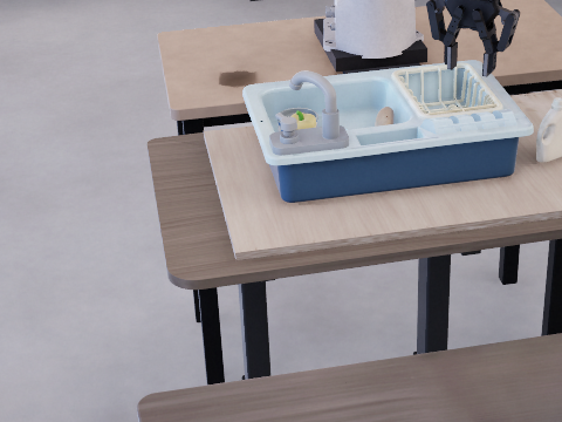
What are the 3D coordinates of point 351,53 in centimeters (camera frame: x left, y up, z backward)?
(-12.8, 28.5, -210.4)

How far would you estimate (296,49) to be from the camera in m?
2.23

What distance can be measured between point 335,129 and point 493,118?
23.4 centimetres

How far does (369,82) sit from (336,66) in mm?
247

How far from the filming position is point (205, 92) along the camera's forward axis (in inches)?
81.69

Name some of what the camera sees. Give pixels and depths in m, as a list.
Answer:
- yellow dish rack [492, 101]: 1.749 m
- blue toy sink [300, 167]: 1.648 m
- white bottle [559, 137]: 1.746 m

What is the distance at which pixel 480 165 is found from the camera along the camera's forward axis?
1701 millimetres

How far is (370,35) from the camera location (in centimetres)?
208.1

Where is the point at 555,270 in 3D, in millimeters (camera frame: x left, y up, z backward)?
(-558, -120, -2366)

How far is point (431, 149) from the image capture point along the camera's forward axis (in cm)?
167.0

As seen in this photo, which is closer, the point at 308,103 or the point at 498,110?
the point at 498,110

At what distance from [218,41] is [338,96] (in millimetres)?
496

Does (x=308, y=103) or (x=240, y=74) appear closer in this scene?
(x=308, y=103)

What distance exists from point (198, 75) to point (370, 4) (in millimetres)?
342

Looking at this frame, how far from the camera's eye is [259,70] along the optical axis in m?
2.15

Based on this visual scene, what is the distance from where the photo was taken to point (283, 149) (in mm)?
1630

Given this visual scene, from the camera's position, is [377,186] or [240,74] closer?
[377,186]

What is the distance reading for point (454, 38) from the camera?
1719 millimetres
